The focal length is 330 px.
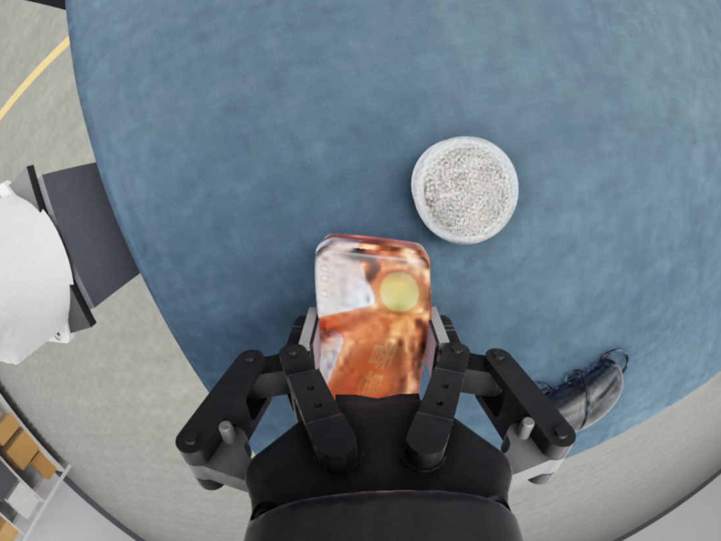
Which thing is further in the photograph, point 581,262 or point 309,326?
point 581,262

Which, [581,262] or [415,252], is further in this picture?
[581,262]

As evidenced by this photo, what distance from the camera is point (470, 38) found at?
0.166 meters

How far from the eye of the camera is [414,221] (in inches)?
8.44

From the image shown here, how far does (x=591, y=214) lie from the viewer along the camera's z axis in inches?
8.17

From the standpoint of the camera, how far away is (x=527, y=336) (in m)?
0.249

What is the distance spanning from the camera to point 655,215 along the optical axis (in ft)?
0.670

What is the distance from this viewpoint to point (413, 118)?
0.189 meters

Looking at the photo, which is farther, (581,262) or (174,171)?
(581,262)

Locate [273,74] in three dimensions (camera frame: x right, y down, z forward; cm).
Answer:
(-5.5, -12.2, 17.8)

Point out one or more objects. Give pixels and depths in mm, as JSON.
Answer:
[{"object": "computer mouse", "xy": [578, 409], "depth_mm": 242}]

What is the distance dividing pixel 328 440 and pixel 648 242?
29.8 centimetres

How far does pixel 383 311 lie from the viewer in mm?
162

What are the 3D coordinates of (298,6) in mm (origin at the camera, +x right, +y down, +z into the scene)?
(-39, -164, 160)

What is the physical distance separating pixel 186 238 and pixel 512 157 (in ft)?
0.769

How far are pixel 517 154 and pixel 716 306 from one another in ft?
1.179

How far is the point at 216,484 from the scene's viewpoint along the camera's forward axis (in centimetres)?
9.5

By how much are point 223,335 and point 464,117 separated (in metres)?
0.241
